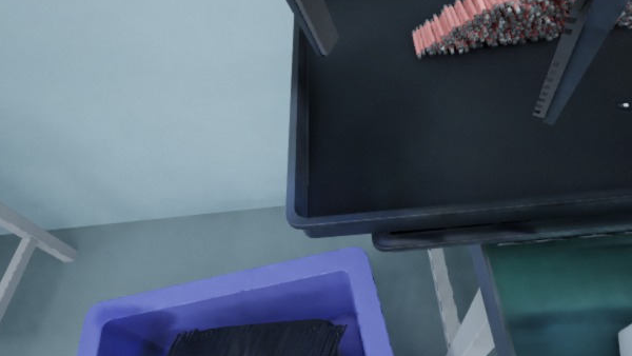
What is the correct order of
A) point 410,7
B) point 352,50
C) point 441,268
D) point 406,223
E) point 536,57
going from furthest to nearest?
point 441,268 → point 410,7 → point 352,50 → point 536,57 → point 406,223

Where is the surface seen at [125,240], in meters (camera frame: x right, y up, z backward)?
(-0.634, -0.209, -1.248)

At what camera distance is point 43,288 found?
1.196 m

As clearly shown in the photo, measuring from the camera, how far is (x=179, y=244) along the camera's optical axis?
47.31 inches

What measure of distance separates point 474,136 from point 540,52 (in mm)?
111

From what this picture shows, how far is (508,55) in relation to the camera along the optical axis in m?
0.323

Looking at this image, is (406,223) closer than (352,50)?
Yes

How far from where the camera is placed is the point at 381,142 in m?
0.291

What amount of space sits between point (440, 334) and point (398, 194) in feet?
2.603

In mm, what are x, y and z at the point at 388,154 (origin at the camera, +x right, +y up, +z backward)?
(54, 18, -284)

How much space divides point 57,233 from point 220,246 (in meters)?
0.634

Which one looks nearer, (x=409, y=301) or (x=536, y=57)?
(x=536, y=57)

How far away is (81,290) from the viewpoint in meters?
1.167

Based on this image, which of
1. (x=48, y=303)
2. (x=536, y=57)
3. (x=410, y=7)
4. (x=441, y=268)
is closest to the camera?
(x=536, y=57)

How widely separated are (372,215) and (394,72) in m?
0.164

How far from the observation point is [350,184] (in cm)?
27.4

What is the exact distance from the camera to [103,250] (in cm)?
124.2

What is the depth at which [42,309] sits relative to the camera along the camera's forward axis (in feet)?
3.781

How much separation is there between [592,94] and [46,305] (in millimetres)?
1433

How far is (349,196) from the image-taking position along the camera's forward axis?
0.268 metres

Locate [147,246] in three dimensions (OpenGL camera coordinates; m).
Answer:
(-0.546, -0.224, -1.218)

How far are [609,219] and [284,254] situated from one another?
3.117ft

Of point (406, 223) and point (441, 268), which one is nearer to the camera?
point (406, 223)
